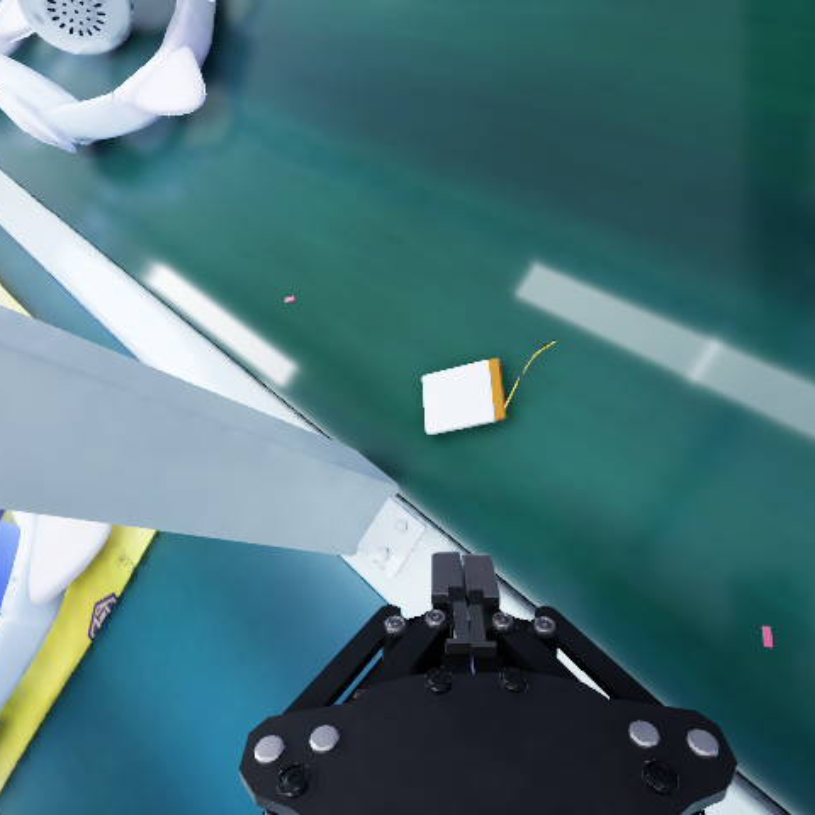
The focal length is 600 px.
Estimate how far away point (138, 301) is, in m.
0.45
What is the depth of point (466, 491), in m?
0.29
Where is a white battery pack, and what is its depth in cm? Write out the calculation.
Location: (442, 391)
Endpoints: (483, 361), (500, 419)
Size in the image = √((500 − 483)² + (419 − 361)²) = 60 px
Physical size ≈ 3.0 cm
Distance from the camera = focal length × physical size / size in the image = 600 × 3.0 / 60 = 30.0 cm
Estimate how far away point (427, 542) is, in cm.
28.3
